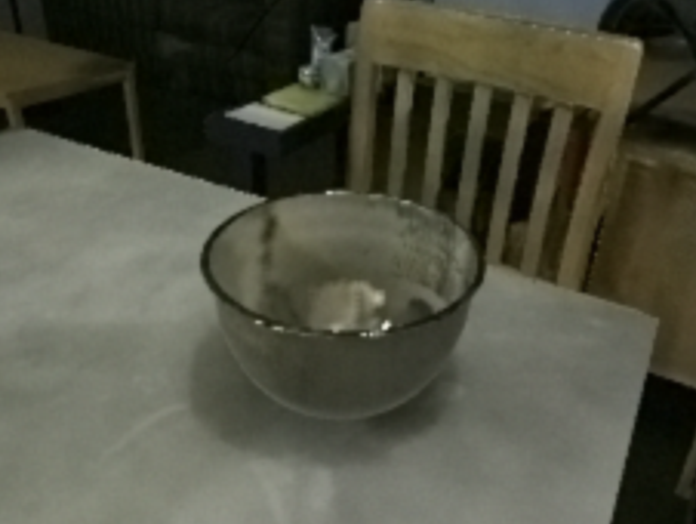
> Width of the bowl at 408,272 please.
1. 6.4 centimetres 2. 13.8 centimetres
2. 13.8 centimetres
